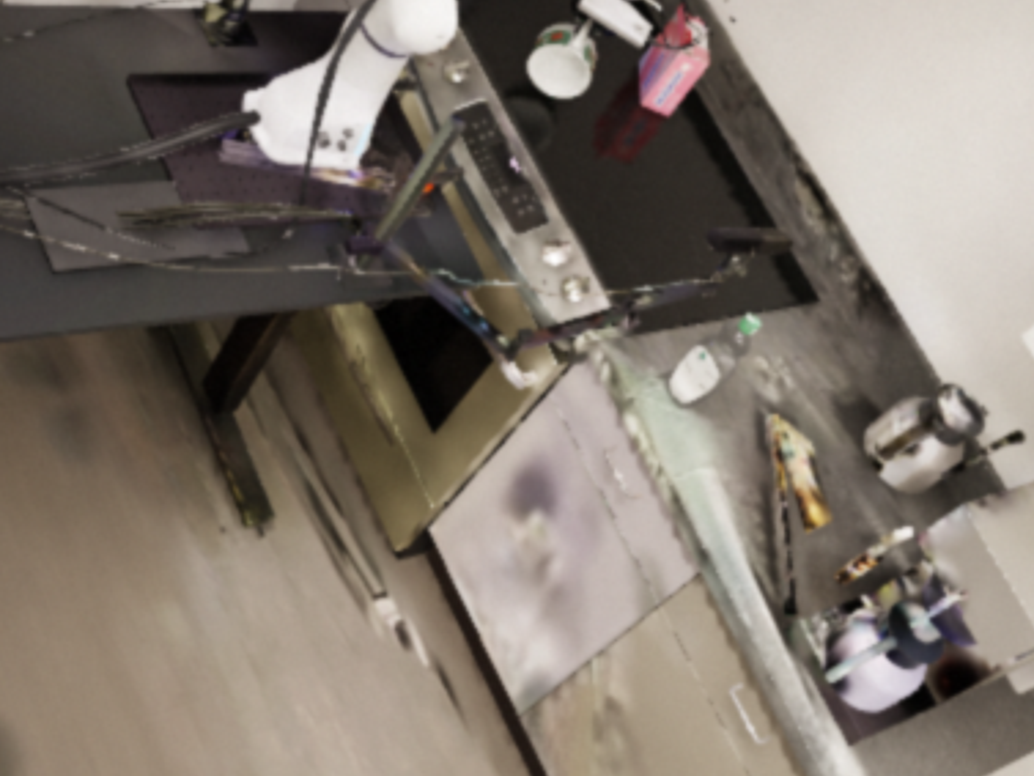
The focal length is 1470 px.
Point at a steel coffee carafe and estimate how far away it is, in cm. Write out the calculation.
Position in the image: (925, 426)
Edges: (880, 473), (970, 394)
Apparent size = sqrt((970 - 880)^2 + (473 - 394)^2) = 120 px
Real size: about 21.6 cm
Depth = focal length * real size / apparent size = 1470 * 21.6 / 120 = 264.6 cm
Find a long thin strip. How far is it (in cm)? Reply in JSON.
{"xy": [788, 582], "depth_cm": 250.6}
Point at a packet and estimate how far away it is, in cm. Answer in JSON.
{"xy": [807, 505], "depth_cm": 262.9}
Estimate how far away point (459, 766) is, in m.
3.146
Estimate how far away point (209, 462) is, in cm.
321.2
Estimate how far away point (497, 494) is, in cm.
296.0
